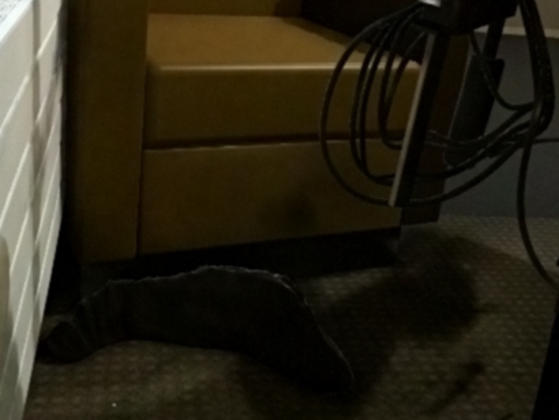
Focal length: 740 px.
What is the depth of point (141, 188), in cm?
128.1
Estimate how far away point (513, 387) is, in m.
1.237
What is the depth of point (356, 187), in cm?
146.4
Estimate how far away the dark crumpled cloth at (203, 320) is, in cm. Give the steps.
Real span ≈ 42.0 cm
Opposite edges: (76, 306), (328, 335)
Span in the image = √((328 - 76)² + (335 - 306)²) = 254 px
Depth = focal length × real span / span in the image = 740 × 42.0 / 254 = 122.4 cm
